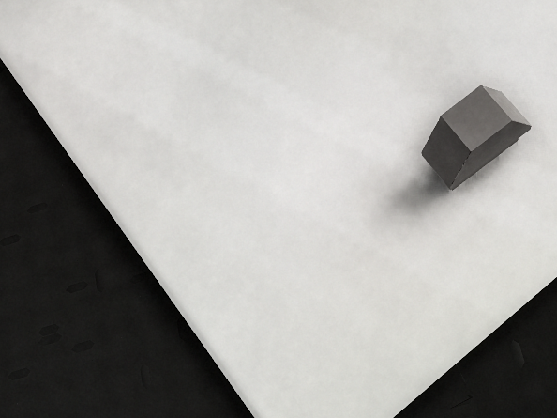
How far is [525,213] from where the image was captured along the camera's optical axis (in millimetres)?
150

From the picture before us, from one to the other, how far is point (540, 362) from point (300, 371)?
5.2cm

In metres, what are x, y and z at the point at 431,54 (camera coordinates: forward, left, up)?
(0.162, -0.036, 0.036)

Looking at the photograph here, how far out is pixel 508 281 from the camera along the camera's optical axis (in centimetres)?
14.8

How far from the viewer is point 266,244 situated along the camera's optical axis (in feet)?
0.539

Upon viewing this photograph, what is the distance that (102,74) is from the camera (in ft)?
0.606

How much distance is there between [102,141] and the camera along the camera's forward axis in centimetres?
18.1

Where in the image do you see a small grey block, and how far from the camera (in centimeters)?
(451, 152), 13.6 centimeters

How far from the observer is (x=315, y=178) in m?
0.164

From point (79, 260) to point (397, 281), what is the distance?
0.081 metres

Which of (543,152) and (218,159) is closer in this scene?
(543,152)

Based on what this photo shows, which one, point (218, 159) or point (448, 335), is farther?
point (218, 159)

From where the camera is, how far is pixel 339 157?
0.537 feet

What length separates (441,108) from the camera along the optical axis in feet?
0.523

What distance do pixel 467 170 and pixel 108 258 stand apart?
92mm

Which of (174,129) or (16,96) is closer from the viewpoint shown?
(174,129)

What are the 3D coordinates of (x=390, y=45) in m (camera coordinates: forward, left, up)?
(0.166, -0.027, 0.039)

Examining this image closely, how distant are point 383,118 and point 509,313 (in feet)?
0.170
